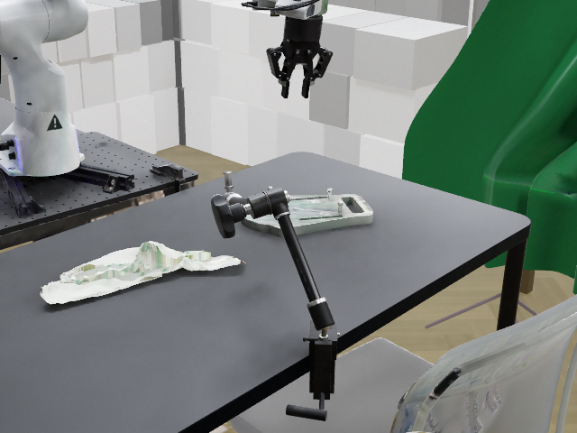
Work out how far the marbled plate @ <312, 217> is from the camera's viewpoint. Answer in cm. -> 189
What distance separates the irregular white fragment @ <109, 266> from the camera? Answer in cm. -> 170
how far between the irregular white fragment @ <109, 266> and the marbled plate @ <312, 217>
Answer in cm. -> 44
What is the distance between the camera and point <189, 196>? Answer in cm. -> 205
